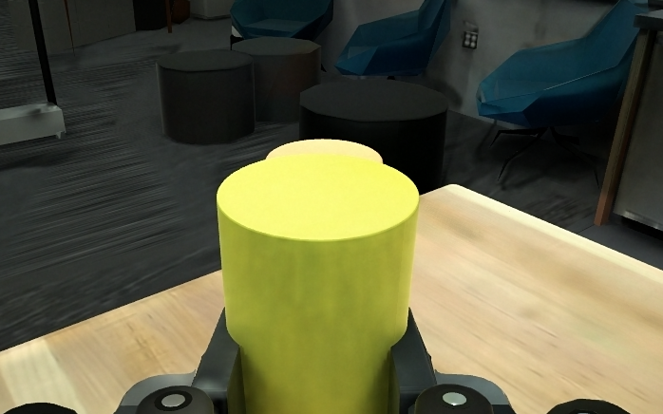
> If you stretched a string from point (253, 195) straight to point (115, 335), how long would it be? I need it in inches.
11.0 inches
> From where this photo was taken, how far away is the yellow cylinder at (299, 226)? I need it in inches.
4.1 inches
> How far does point (216, 318) lie from the point of view of this shot? I need it in inches.
14.7 inches
> Distance between point (201, 348) and the yellow cylinder at (299, 226) please
I need it in inches.
10.4 inches
> Of point (253, 195) and point (201, 348), which lies nearer to the camera?
point (253, 195)
> Distance between point (331, 291) and point (216, 318) please
I need it in inches.
11.2 inches
> I need the actual distance from point (364, 278) to point (291, 348), not the on-screen one. I need it in inches.
0.7 inches
> Find the distance between point (364, 278) and the camera. I need it in inches.
4.1 inches
